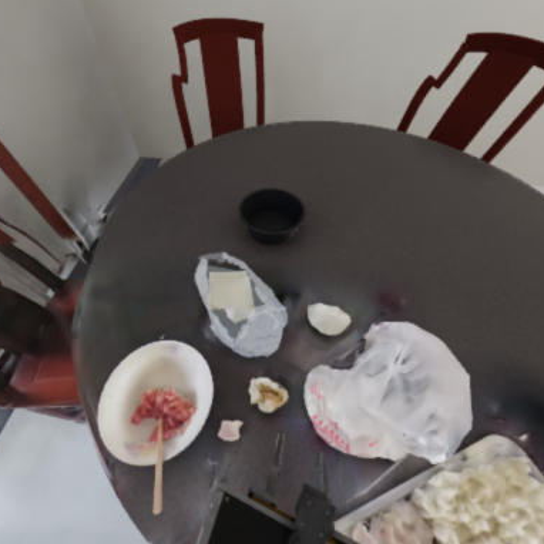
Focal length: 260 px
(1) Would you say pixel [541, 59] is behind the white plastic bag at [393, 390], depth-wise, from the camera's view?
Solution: yes
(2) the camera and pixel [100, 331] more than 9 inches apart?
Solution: yes
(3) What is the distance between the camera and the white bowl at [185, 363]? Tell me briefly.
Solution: Roughly 18.6 inches from the viewpoint.
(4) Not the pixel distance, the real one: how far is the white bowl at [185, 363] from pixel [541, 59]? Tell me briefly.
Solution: Estimated: 61.6 inches.
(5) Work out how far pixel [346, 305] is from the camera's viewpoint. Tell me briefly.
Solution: 23.5 inches from the camera.
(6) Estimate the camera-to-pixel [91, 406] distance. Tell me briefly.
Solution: It's roughly 17.7 inches from the lens.
